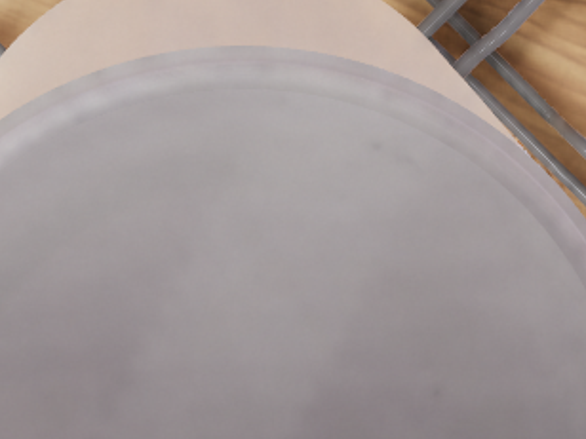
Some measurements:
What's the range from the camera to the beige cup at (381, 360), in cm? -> 10.6cm
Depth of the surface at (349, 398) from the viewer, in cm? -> 10.6cm
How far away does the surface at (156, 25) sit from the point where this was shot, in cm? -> 12.5cm
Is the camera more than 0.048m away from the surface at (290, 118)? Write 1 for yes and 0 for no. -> 1
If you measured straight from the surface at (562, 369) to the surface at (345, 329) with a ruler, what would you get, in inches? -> 0.6in
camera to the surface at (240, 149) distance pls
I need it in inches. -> 4.1in
